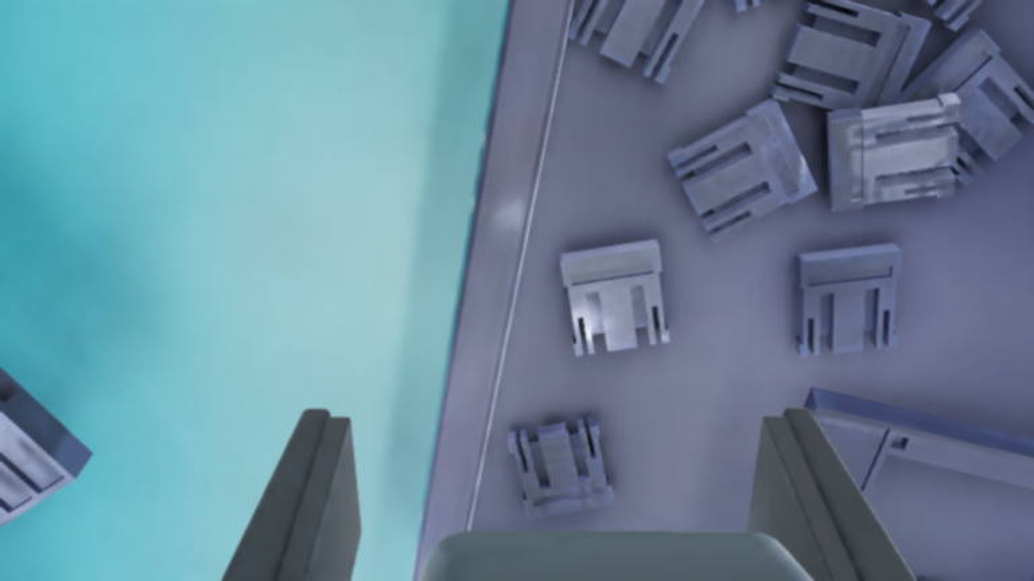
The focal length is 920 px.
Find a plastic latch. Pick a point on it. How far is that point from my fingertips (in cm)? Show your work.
Where the fingertips would meet: pixel (555, 474), depth: about 14.2 cm
Plastic latch: pixel (839, 293), depth: about 17.5 cm
Forward = object depth - fingertip depth = 17.5 - 14.2 = 3.3 cm
Right of the fingertips: about 5.5 cm
Down from the fingertips: about -2.8 cm
Straight-line distance = sqrt(forward^2 + right^2 + down^2) = sqrt(3.3^2 + 5.5^2 + (-2.8)^2) = 7.0 cm
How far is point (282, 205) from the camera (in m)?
0.185
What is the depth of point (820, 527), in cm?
11.5
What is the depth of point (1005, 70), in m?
0.156
